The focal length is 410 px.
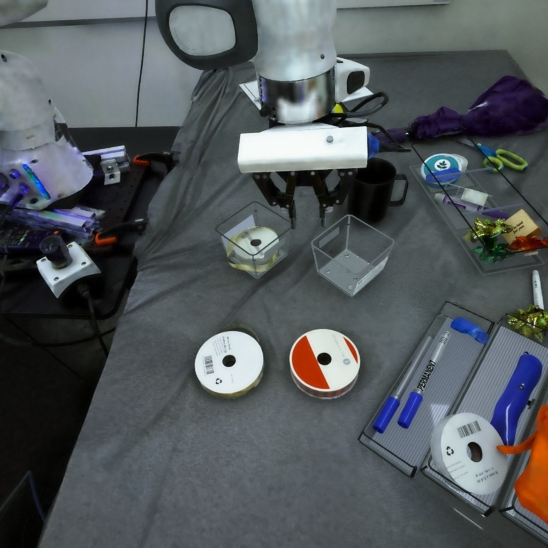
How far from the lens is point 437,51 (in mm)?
1276

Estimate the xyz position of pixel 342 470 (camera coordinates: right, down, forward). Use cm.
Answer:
(8.5, 24.6, 51.1)

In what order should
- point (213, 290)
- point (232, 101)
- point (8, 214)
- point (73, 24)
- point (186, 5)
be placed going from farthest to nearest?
point (73, 24), point (232, 101), point (8, 214), point (213, 290), point (186, 5)

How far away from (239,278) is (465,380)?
39.2 centimetres

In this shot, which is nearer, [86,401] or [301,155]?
[301,155]

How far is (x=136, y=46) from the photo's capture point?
4.378ft

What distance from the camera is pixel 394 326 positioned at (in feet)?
2.110

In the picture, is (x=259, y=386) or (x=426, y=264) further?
(x=426, y=264)

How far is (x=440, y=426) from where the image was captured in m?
0.465

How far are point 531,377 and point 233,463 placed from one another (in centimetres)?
39.5

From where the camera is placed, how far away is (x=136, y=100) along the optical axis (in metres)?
1.475

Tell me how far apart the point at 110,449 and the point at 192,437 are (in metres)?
0.109

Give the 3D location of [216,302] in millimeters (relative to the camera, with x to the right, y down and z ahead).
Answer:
(-98, 48, 696)

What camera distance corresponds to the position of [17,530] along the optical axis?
1.127 meters

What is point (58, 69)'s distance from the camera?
1.411 m

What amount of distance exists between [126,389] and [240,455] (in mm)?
198

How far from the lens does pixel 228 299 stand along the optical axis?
2.290 feet
